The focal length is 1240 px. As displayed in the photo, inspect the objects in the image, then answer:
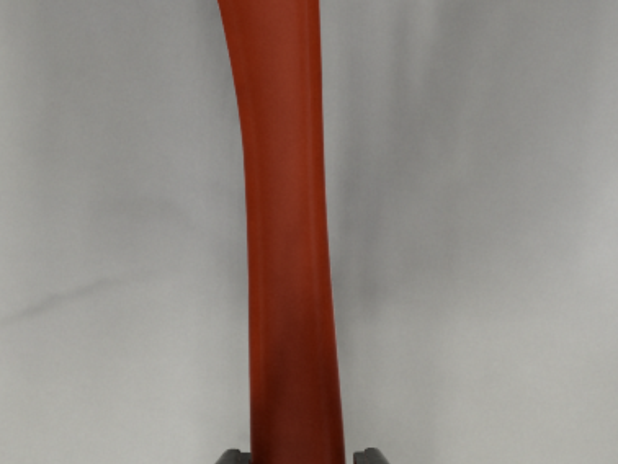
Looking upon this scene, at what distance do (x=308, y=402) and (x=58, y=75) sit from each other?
0.163 ft

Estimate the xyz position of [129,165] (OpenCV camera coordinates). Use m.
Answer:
(-0.023, -0.008, 0.156)

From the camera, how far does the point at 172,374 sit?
0.174 metres

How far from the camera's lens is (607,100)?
151mm

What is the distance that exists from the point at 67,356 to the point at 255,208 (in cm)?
5.4

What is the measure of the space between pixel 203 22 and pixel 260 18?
0.086 feet

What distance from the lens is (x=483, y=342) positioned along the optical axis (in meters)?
0.171

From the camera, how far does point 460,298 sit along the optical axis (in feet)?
0.548

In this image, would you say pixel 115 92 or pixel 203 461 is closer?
pixel 115 92

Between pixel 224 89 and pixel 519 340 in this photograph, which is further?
pixel 519 340

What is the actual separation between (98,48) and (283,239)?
36 millimetres

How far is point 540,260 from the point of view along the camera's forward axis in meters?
0.164

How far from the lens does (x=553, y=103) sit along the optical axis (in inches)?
5.97

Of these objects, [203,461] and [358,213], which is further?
[203,461]

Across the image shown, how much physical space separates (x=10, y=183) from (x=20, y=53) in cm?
1.9

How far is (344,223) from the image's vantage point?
0.527ft

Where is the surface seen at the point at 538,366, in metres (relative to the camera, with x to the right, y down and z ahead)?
(0.032, 0.019, 0.173)

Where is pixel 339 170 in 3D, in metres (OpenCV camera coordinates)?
(0.004, -0.008, 0.156)

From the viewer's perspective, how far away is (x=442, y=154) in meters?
0.155

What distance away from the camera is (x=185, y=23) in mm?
146

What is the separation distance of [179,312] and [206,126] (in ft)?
0.095
